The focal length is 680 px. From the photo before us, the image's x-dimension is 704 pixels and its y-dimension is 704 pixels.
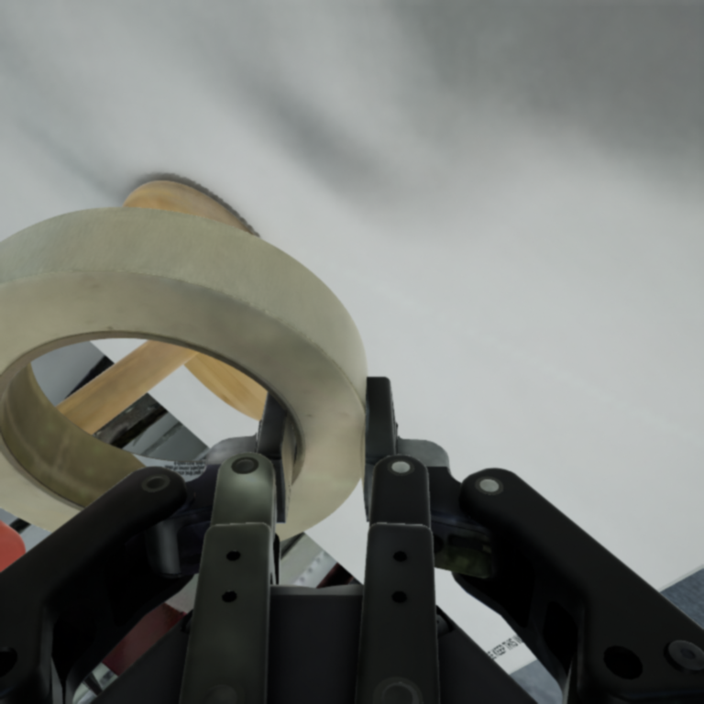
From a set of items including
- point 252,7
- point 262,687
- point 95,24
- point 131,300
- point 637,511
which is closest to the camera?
point 262,687

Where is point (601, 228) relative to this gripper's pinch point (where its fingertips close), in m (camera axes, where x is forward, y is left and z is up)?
(0.018, -0.083, 0.054)

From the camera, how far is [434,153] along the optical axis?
237mm

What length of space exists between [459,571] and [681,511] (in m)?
0.15

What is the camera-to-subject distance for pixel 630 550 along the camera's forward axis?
295 millimetres

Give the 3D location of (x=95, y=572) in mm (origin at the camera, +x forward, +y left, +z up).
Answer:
(128, 48, -41)

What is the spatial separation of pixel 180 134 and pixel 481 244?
0.551 feet

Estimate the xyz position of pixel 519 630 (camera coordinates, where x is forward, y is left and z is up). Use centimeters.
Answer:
(14.0, -3.4, -5.7)

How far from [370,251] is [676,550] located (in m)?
0.17

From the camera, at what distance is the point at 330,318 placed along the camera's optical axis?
16.8 cm

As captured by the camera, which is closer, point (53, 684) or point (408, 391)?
point (53, 684)

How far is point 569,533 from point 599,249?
11.5 centimetres

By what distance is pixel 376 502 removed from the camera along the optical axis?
139 millimetres

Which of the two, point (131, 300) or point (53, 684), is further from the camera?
point (131, 300)

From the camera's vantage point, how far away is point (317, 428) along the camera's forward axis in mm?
177

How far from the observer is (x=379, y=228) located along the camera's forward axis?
0.910 feet

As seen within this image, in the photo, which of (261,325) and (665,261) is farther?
(665,261)

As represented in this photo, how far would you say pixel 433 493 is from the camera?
0.15m

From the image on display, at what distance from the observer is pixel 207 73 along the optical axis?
0.29 m

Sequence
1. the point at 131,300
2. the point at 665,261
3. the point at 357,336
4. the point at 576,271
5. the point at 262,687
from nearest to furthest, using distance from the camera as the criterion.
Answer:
the point at 262,687 → the point at 131,300 → the point at 357,336 → the point at 665,261 → the point at 576,271

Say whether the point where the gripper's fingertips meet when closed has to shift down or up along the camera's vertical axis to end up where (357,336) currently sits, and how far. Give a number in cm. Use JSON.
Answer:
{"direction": "up", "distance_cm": 2.0}

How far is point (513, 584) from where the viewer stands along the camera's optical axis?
0.15m

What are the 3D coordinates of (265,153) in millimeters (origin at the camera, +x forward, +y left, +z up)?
(297, 38, 86)

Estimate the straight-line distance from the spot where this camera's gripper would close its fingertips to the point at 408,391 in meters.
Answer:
0.14

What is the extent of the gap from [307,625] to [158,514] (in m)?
0.04

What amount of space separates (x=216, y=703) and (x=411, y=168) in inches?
7.69

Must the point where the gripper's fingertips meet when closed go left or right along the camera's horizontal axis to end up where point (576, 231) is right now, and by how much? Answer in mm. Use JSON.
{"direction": "right", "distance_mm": 77}
